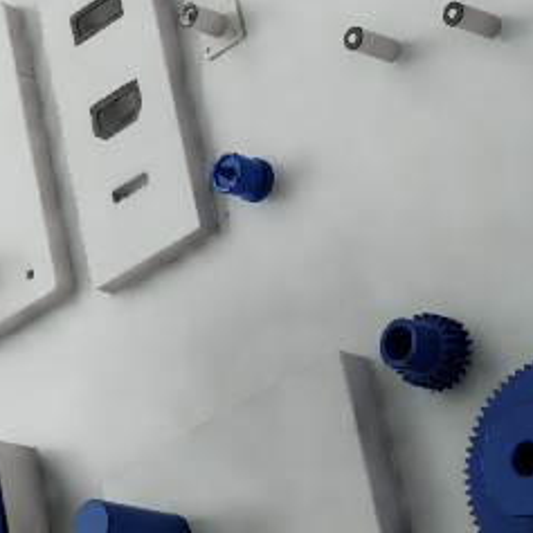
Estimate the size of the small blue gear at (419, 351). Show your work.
Actual size ≈ 2.7 cm
Endpoints: (380, 351), (472, 351)
Size in the image = 472 − 380 = 92 px
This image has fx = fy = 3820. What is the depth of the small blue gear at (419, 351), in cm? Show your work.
Distance from the camera = focal length × actual size / size in the image = 3820 × 2.7 / 92 = 112.1 cm
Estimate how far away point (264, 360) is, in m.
1.199
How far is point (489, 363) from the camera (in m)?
1.132
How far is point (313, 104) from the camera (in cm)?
120.6
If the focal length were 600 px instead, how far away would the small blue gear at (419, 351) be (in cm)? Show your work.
Distance from the camera = focal length × actual size / size in the image = 600 × 2.7 / 92 = 17.6 cm
